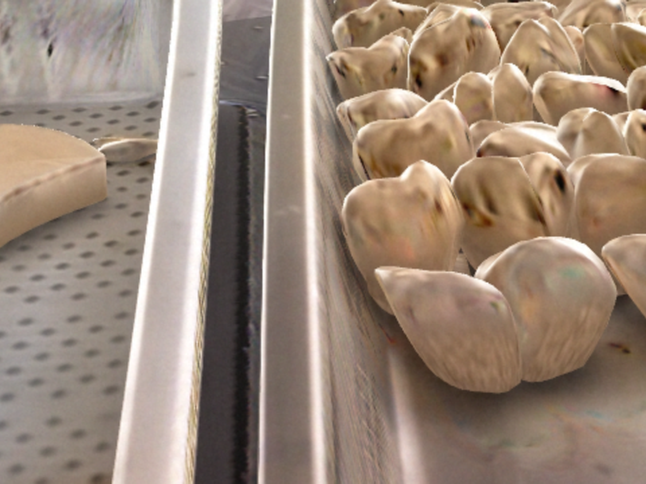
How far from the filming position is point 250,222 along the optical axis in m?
0.54

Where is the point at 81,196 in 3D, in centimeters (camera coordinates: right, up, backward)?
(-7.6, 1.4, -53.1)

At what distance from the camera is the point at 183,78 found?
503 millimetres

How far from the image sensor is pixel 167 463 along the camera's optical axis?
312 mm

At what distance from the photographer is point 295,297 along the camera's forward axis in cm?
38.1

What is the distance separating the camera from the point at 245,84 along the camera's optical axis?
64.8cm

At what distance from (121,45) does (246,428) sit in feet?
0.76

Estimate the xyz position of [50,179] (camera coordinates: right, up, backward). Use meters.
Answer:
(-0.084, 0.019, -0.517)

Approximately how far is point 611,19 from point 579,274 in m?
0.20

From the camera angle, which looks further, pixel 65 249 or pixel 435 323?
pixel 65 249

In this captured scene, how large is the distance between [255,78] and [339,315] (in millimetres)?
265

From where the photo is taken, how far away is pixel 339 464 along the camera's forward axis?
333 millimetres

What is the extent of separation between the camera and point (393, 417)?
0.41m

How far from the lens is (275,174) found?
0.45 metres

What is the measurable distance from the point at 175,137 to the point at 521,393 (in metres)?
0.12

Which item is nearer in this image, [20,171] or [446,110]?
[446,110]

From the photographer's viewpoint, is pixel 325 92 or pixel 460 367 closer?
pixel 460 367
